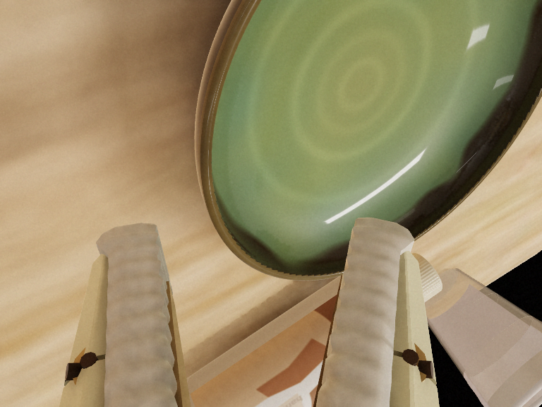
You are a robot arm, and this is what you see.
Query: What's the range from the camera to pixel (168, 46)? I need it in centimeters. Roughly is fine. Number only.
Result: 17
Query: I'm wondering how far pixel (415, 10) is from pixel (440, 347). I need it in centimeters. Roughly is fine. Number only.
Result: 93
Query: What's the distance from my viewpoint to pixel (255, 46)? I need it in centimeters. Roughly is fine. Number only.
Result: 17
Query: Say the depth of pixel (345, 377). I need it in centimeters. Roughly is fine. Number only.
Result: 8
